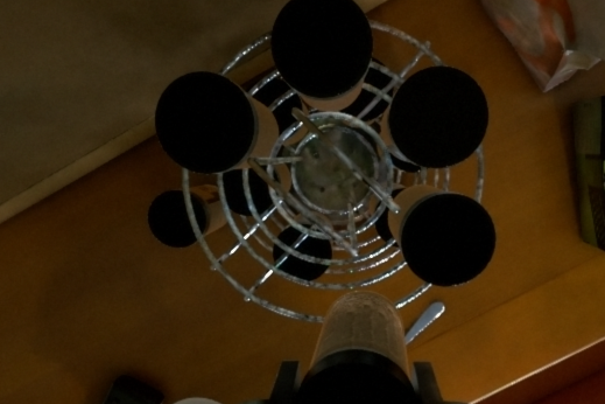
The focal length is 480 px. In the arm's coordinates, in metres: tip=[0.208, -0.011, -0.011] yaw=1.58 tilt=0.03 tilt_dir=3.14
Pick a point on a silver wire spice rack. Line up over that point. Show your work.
Silver wire spice rack: pixel (328, 172)
Spot straight below the gripper: (353, 324)
Offset right in the picture ≈ -0.021 m
Offset up in the picture ≈ 0.074 m
Picture right, in the arm's axes = (cos(yaw), sin(yaw)) = (cos(1.58), sin(1.58)) = (-0.009, 1.000)
Picture up, in the arm's axes = (-sin(yaw), cos(yaw)) = (-1.000, -0.009)
Move = offset right × picture right + offset up × picture up = -0.021 × (-0.009, 1.000) + 0.074 × (-1.000, -0.009) = (-0.074, -0.022) m
New position = tip + move = (0.208, -0.011) + (-0.074, -0.022) = (0.134, -0.033) m
Distance to move = √((-0.074)² + (-0.022)²) = 0.077 m
Lined up already (within 0.02 m)? 0.077 ≥ 0.02, so no
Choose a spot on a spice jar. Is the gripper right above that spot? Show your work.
Spice jar: pixel (209, 116)
Spot straight below the gripper: (353, 324)
Offset right in the picture ≈ -0.065 m
Offset up in the picture ≈ 0.106 m
Picture right, in the arm's axes = (cos(yaw), sin(yaw)) = (cos(1.58), sin(1.58)) = (-0.009, 1.000)
Picture up, in the arm's axes = (-sin(yaw), cos(yaw)) = (-1.000, -0.009)
Move = offset right × picture right + offset up × picture up = -0.065 × (-0.009, 1.000) + 0.106 × (-1.000, -0.009) = (-0.105, -0.066) m
New position = tip + move = (0.208, -0.011) + (-0.105, -0.066) = (0.103, -0.077) m
Distance to move = √((-0.105)² + (-0.066)²) = 0.124 m
Lined up (within 0.02 m)? 0.124 ≥ 0.02, so no
